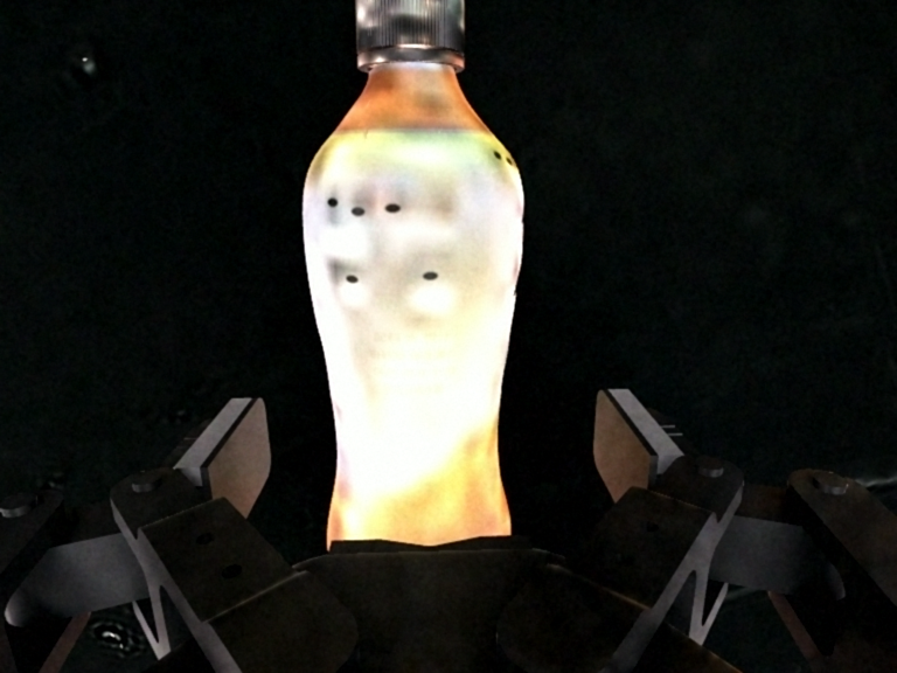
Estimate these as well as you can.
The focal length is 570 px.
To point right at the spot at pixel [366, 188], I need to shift 16 millimetres left and 59 millimetres up.
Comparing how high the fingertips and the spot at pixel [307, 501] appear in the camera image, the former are higher.
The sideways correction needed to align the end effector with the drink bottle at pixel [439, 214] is 2 millimetres right.
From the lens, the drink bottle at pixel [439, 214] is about 148 millimetres away.
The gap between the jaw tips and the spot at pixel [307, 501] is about 119 millimetres.
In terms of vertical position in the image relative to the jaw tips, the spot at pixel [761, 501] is further down.
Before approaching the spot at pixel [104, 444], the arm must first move 136 millimetres left and 46 millimetres down.
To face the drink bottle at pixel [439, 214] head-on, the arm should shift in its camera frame up.
